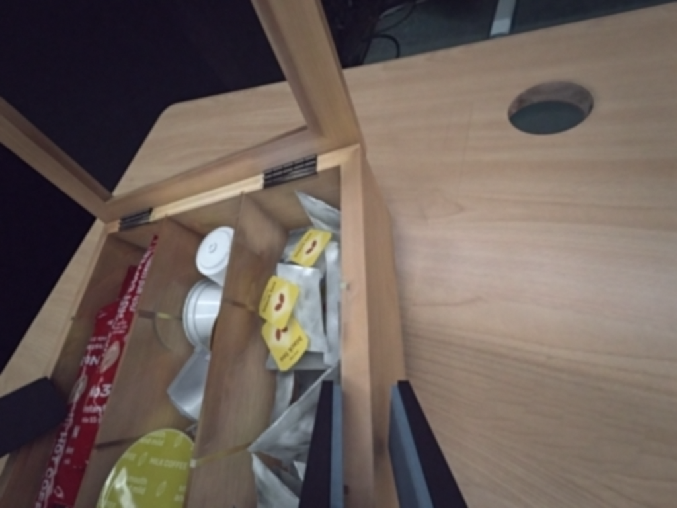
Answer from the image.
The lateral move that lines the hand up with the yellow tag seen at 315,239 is 2.4 centimetres left.
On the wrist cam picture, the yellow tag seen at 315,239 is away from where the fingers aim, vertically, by 5.2 centimetres up.
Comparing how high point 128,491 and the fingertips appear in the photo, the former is lower.
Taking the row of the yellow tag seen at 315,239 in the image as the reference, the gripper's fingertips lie below it.
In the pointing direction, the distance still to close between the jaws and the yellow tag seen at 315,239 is 8.1 centimetres.
